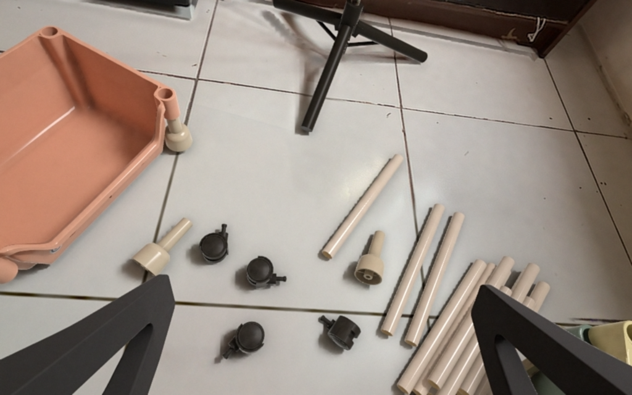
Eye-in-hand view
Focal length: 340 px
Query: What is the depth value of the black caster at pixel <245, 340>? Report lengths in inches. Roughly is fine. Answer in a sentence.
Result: The black caster at pixel <245, 340> sits about 17in away.
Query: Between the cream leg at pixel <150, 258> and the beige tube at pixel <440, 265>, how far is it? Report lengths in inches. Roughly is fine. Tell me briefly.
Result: Approximately 17in.
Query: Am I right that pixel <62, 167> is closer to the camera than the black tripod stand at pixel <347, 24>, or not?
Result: Yes.
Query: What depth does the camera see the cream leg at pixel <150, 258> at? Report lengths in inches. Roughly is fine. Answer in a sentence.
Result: It's roughly 17in from the lens.
